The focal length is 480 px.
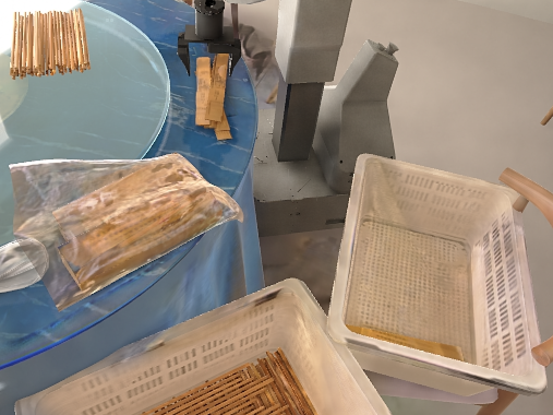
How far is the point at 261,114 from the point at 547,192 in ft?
3.650

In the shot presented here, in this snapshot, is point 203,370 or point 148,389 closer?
point 148,389

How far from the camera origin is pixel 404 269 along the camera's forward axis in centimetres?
123.6

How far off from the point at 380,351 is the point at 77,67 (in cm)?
88.3

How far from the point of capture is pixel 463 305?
1.181 meters

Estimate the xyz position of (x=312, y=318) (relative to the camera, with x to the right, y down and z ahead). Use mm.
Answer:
(69, 212, 915)

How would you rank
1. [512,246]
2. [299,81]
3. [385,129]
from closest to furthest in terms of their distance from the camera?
1. [512,246]
2. [299,81]
3. [385,129]

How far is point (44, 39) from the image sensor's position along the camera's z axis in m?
1.127

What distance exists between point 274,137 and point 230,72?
684 mm

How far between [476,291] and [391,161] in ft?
1.260

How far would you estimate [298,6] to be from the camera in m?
1.262

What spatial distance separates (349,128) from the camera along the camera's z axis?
1.597 metres

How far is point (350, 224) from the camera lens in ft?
3.502

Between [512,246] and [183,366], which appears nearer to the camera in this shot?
[183,366]

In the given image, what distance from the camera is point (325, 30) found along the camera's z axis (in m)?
1.331

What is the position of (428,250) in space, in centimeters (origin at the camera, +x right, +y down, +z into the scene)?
(40.8, 11.6, 128.4)

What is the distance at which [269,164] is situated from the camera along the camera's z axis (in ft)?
5.613
